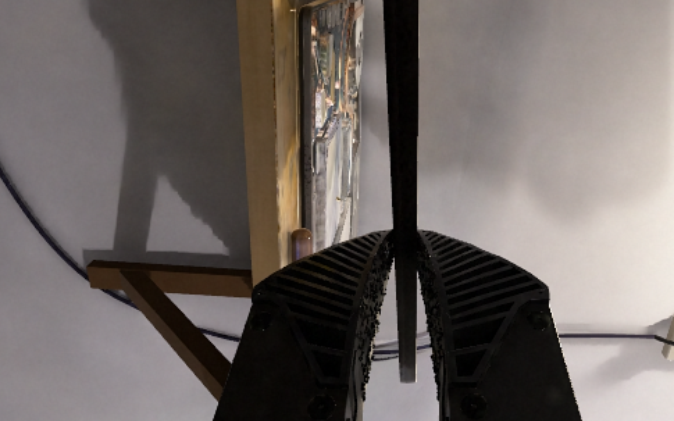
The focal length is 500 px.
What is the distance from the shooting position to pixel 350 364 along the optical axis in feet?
0.336

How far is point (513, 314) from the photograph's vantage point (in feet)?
0.350

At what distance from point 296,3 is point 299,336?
10.04 inches

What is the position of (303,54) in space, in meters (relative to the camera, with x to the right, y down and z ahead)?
(-0.021, -0.100, 0.318)

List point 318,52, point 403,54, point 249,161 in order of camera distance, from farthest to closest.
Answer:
point 318,52, point 249,161, point 403,54

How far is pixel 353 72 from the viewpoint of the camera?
1.531ft

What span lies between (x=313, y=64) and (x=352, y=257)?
22.1 centimetres

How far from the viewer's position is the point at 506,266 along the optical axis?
0.122 meters

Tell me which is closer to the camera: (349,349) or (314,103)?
(349,349)

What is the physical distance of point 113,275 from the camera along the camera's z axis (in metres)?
0.700

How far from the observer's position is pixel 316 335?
0.114 metres

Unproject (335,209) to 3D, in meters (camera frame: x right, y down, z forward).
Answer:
(-0.001, -0.002, 0.433)

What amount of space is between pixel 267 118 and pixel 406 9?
8.05 inches

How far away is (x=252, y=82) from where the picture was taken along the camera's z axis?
28.1 centimetres

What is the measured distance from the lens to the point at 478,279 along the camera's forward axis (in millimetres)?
118

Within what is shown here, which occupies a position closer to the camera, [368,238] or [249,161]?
[368,238]

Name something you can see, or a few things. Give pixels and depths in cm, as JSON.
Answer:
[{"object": "open black laptop", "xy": [323, 82], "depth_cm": 35.9}]

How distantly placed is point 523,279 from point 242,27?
0.211 meters
